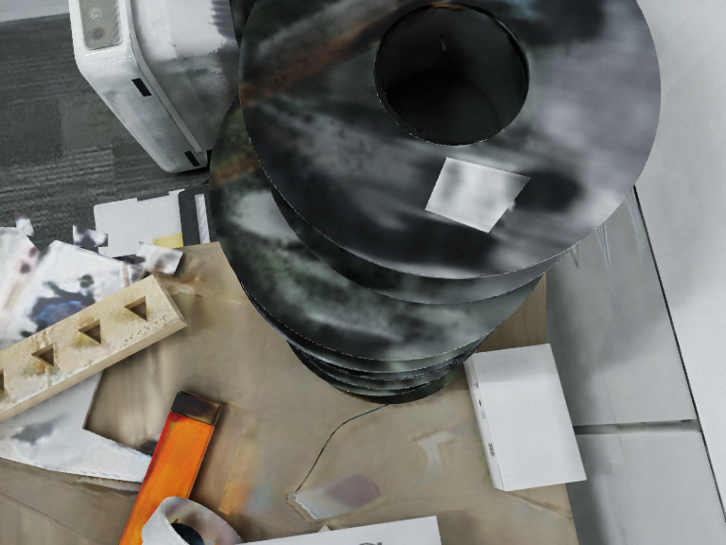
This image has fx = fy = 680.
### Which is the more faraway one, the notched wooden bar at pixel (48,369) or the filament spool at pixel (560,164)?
the notched wooden bar

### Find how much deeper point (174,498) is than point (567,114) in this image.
30.9 centimeters

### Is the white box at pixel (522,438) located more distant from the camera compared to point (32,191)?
no

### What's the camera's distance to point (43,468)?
66.6 centimeters

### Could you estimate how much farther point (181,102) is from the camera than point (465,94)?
85.4 centimeters

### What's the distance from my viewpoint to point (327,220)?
30.2 centimeters

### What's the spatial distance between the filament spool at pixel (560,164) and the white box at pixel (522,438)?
38.3 centimeters

